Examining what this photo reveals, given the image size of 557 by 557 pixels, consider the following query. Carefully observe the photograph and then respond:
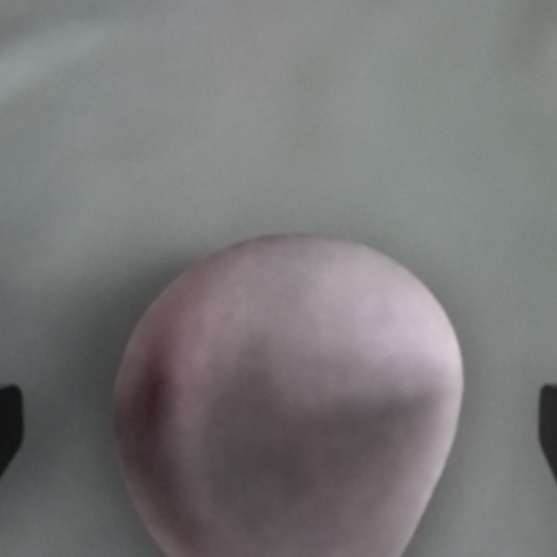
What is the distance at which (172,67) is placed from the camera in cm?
18.9

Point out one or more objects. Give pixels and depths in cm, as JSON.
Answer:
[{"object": "pink egg", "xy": [319, 385], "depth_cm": 8.7}]

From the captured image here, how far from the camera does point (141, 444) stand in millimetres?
89

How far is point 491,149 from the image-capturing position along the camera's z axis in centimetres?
16.2

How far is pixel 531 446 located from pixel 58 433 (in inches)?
4.30

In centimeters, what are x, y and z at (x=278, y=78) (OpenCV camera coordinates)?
(0.0, -6.9, 18.3)

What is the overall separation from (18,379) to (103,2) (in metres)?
0.143

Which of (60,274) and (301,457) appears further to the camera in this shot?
(60,274)

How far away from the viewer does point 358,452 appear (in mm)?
89

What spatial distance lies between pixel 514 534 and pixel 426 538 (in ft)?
0.062

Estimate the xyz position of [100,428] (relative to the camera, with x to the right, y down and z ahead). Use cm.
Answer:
(-4.1, 3.4, 13.8)

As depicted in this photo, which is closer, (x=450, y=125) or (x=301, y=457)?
(x=301, y=457)

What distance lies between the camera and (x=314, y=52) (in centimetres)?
18.7

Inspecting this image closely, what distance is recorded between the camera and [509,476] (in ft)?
0.405

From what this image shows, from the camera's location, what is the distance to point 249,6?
201mm

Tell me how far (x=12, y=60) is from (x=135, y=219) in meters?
0.084

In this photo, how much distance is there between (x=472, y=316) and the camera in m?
0.140
